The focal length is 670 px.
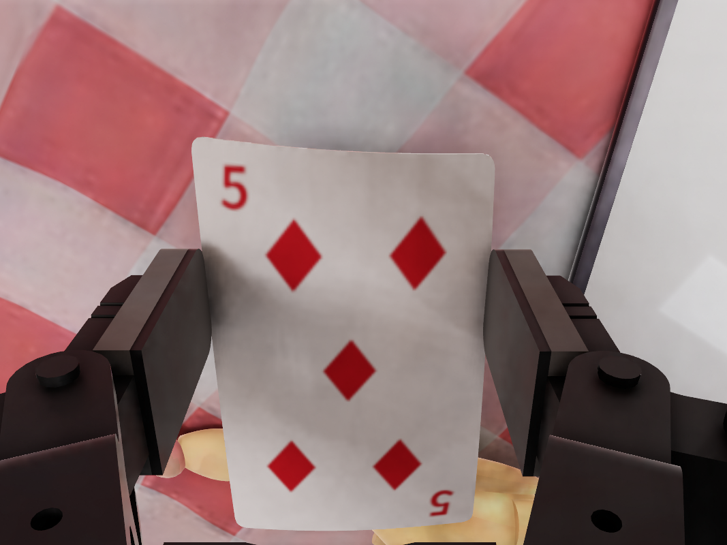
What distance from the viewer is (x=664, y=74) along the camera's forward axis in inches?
6.43

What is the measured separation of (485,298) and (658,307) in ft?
0.282

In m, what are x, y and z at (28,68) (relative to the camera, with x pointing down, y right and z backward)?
(-0.051, -0.083, -0.166)

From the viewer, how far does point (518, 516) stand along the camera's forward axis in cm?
19.1

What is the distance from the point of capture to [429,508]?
0.153 meters

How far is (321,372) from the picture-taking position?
0.135 m

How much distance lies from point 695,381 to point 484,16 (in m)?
0.124

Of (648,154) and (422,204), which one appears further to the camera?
(648,154)

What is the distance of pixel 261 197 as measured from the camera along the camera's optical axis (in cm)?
12.1

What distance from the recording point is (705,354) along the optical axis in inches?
7.78

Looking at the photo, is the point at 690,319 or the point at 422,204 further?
the point at 690,319

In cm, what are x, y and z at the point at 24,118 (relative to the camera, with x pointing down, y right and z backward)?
(-3.9, -8.7, -17.2)

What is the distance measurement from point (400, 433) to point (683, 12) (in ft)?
0.385

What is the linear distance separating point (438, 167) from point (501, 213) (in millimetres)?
69

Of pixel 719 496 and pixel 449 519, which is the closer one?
pixel 719 496

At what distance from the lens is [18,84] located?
16.8cm

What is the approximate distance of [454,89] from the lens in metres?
0.169

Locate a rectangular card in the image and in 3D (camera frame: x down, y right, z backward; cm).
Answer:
(347, 308), at (0.7, -0.3, -12.8)
